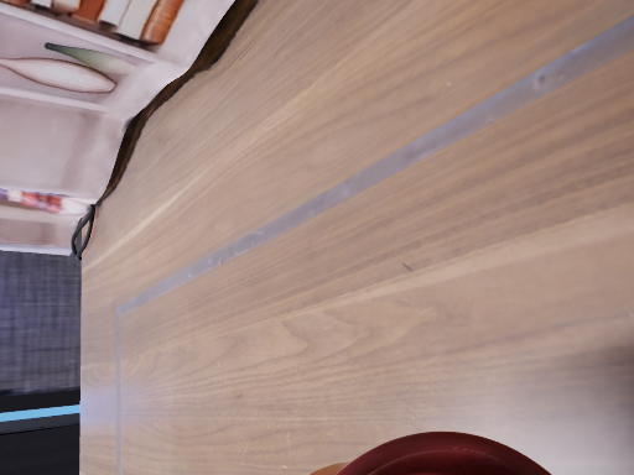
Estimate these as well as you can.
The camera sees point (244, 95) at a depth of 52.9 cm.
Point (555, 292) sits 26.0 cm from the camera.
The 3D distance between point (78, 40) and point (555, 292) comes to 47.7 cm.
The camera is separated from point (461, 410) by 29.9 cm.
Of point (489, 296) and point (363, 186), the more remote from the camera is point (363, 186).
